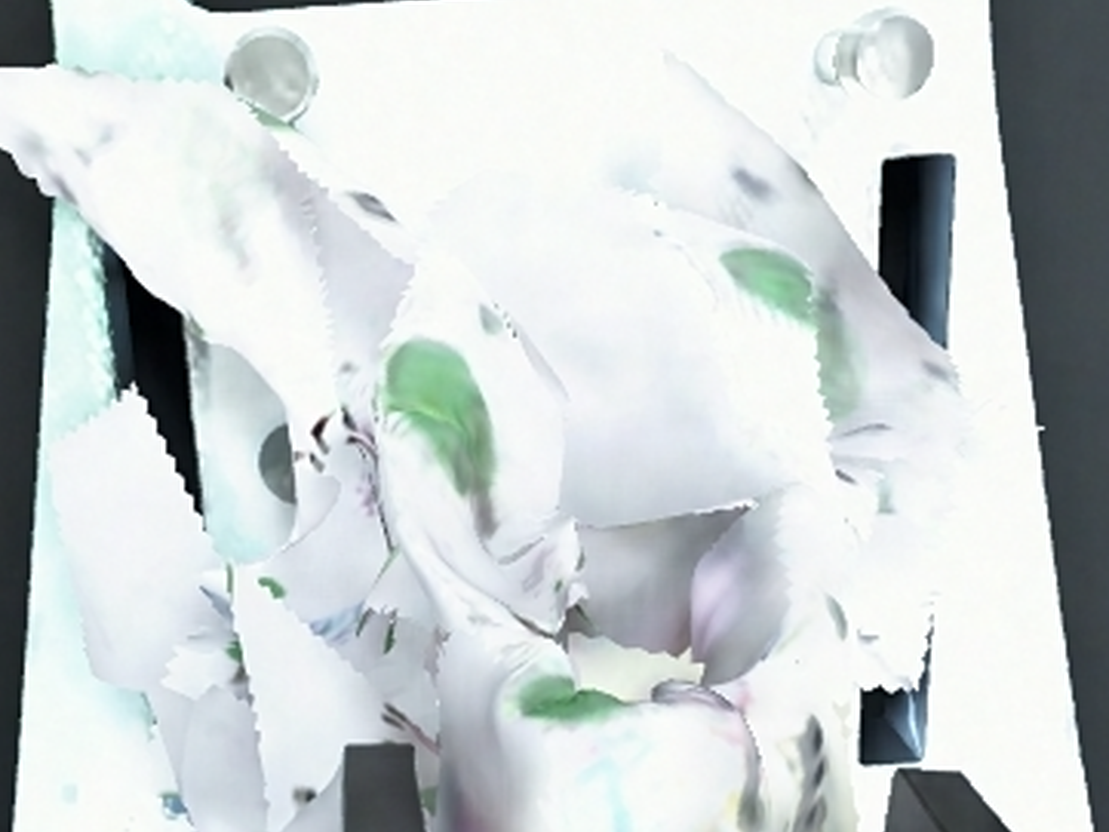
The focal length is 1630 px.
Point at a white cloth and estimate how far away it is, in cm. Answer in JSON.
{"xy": [594, 501], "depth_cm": 20.8}
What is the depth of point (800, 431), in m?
0.194
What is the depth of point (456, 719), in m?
0.149
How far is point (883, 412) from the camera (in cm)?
22.3
